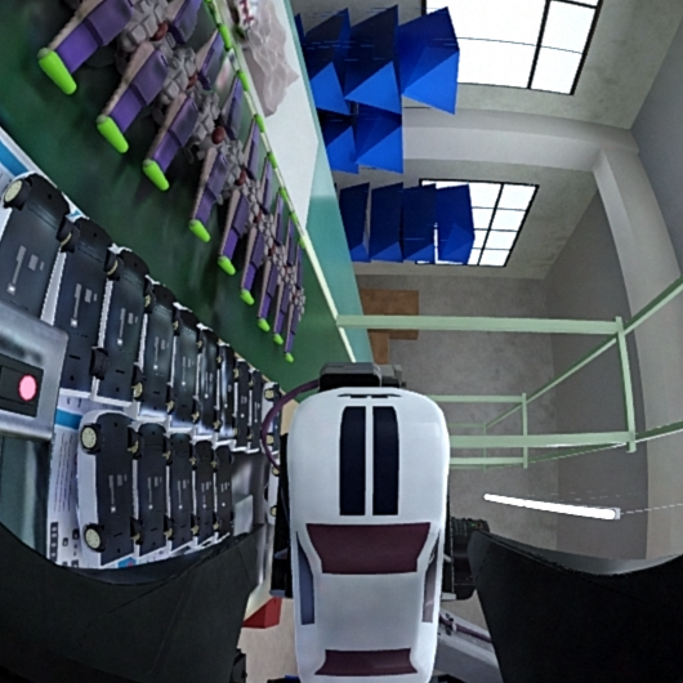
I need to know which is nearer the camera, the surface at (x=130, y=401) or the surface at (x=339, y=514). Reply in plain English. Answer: The surface at (x=339, y=514) is in front.
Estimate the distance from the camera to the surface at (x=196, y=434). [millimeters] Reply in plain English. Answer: The camera is 422 millimetres from the surface at (x=196, y=434).
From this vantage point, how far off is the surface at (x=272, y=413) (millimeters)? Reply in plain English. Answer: 321 millimetres.
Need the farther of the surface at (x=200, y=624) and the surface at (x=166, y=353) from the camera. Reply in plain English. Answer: The surface at (x=166, y=353) is more distant.
